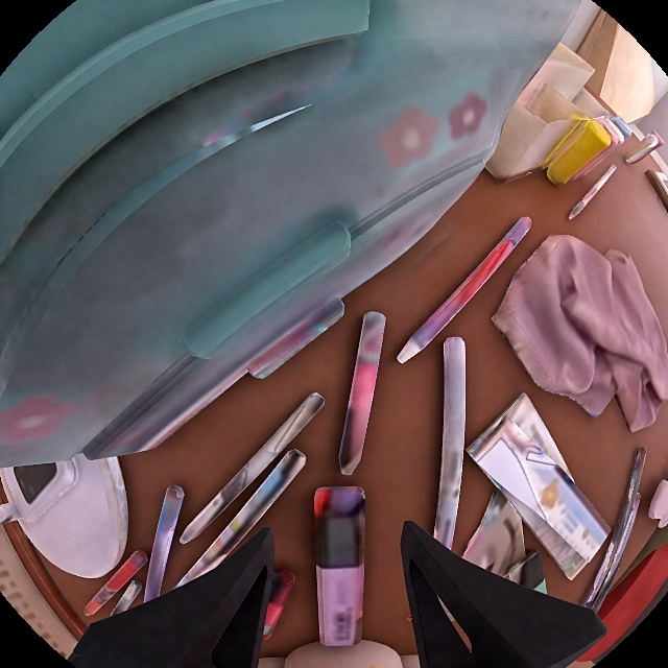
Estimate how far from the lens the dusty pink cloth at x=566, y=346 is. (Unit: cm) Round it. 13 centimeters from the camera.
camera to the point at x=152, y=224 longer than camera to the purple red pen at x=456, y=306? No
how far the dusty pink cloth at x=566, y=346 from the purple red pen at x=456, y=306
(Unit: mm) Roughly 77 millimeters in a straight line.
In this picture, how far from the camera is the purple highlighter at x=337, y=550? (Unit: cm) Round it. About 12 centimeters from the camera.
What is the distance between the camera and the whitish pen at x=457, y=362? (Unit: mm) The depth is 136 millimeters.
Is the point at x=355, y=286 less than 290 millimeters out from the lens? Yes
